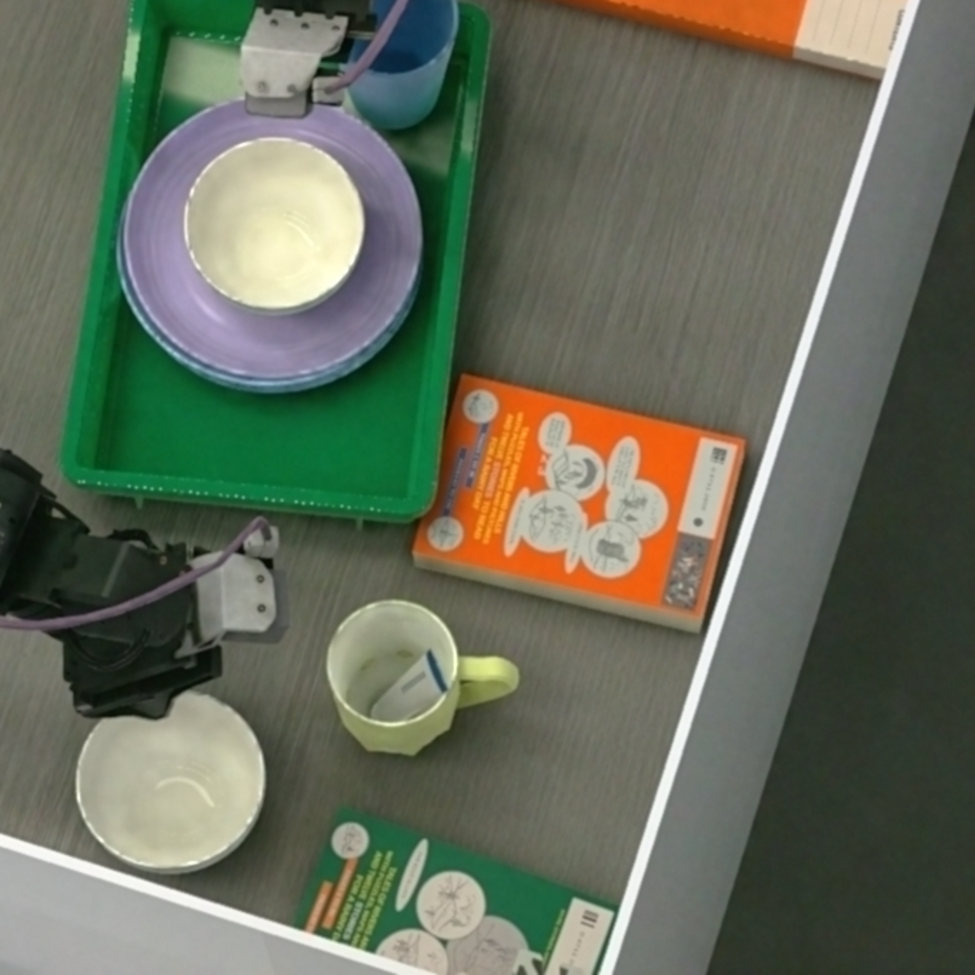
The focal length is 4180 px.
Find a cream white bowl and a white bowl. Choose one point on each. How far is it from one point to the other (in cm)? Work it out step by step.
Cream white bowl: at (263, 211), depth ≈ 282.6 cm
White bowl: at (172, 787), depth ≈ 271.9 cm
Difference in the image plane ≈ 38.0 cm
Depth difference = 282.6 - 271.9 = 10.7 cm
Total distance = √(difference in the image plane² + depth difference²) = √(38.0² + 10.7²) = 39.5 cm
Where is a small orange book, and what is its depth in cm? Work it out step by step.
Position in the image: (651, 544)
Opposite edges: (555, 599), (601, 407)
Apparent size = √((601 - 555)² + (599 - 407)²) = 197 px
Actual size ≈ 13.4 cm
Distance from the camera = focal length · actual size / apparent size = 4180 · 13.4 / 197 = 284.3 cm
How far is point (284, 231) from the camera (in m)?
2.825
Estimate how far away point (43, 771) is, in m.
2.728
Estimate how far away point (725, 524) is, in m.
2.788
